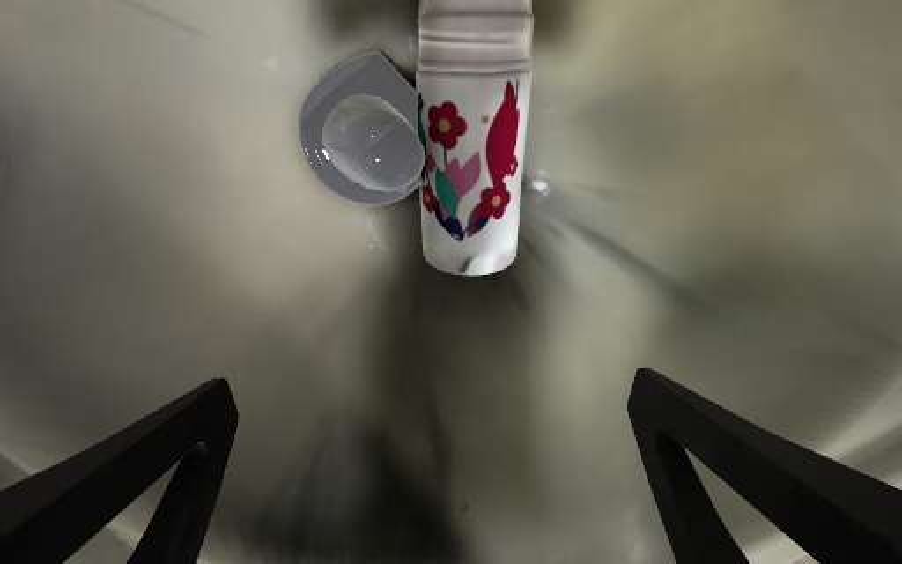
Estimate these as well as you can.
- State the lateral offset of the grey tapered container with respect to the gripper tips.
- left by 2.2 inches
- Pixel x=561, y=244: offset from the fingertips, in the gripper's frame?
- right by 4.0 inches, down by 2.9 inches and forward by 9.3 inches
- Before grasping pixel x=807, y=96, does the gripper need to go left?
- no
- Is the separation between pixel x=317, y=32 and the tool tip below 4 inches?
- no
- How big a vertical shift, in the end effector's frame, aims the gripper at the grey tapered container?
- up by 0.8 inches
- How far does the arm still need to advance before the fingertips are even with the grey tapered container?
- 7.8 inches
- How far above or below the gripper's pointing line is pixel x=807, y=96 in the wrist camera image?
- up by 1.8 inches
